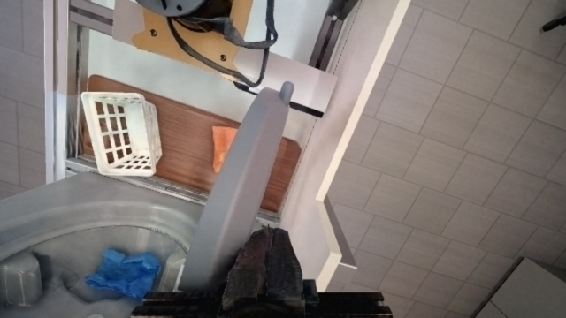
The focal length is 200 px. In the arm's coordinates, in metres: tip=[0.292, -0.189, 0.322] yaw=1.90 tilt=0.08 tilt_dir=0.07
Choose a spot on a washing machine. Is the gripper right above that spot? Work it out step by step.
Washing machine: at (46, 216)
Where the gripper would land: (282, 143)
Offset right in the image ≈ -0.332 m
Offset up in the image ≈ -0.071 m
Image right, in the arm's axes = (cos(yaw), sin(yaw)) = (cos(1.90), sin(1.90)) = (-0.323, 0.946)
Image up, in the arm's axes = (-sin(yaw), cos(yaw)) = (-0.946, -0.323)
Move = offset right * image right + offset up * image up = -0.332 * (-0.323, 0.946) + (-0.071) * (-0.946, -0.323) = (0.174, -0.291) m
Goal = tip + move = (0.292, -0.189) + (0.174, -0.291) = (0.466, -0.480) m
Length of the move = sqrt(0.174^2 + (-0.291)^2) = 0.339 m
Lined up (within 0.02 m)? 0.339 >= 0.02, so no
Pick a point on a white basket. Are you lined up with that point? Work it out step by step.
White basket: at (137, 123)
Where the gripper would land: (282, 143)
Offset right in the image ≈ -0.293 m
Offset up in the image ≈ 0.043 m
Image right, in the arm's axes = (cos(yaw), sin(yaw)) = (cos(1.90), sin(1.90)) = (-0.323, 0.946)
Image up, in the arm's axes = (-sin(yaw), cos(yaw)) = (-0.946, -0.323)
Move = offset right * image right + offset up * image up = -0.293 * (-0.323, 0.946) + 0.043 * (-0.946, -0.323) = (0.054, -0.291) m
Goal = tip + move = (0.292, -0.189) + (0.054, -0.291) = (0.346, -0.480) m
Length of the move = sqrt(0.054^2 + (-0.291)^2) = 0.296 m
Lined up (within 0.02 m)? 0.296 >= 0.02, so no
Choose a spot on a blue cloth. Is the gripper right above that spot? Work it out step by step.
Blue cloth: at (122, 272)
Where the gripper would land: (282, 143)
Offset right in the image ≈ -0.275 m
Offset up in the image ≈ -0.199 m
Image right, in the arm's axes = (cos(yaw), sin(yaw)) = (cos(1.90), sin(1.90)) = (-0.323, 0.946)
Image up, in the arm's axes = (-sin(yaw), cos(yaw)) = (-0.946, -0.323)
Move = offset right * image right + offset up * image up = -0.275 * (-0.323, 0.946) + (-0.199) * (-0.946, -0.323) = (0.277, -0.196) m
Goal = tip + move = (0.292, -0.189) + (0.277, -0.196) = (0.569, -0.385) m
Length of the move = sqrt(0.277^2 + (-0.196)^2) = 0.339 m
Lined up (within 0.02 m)? 0.339 >= 0.02, so no
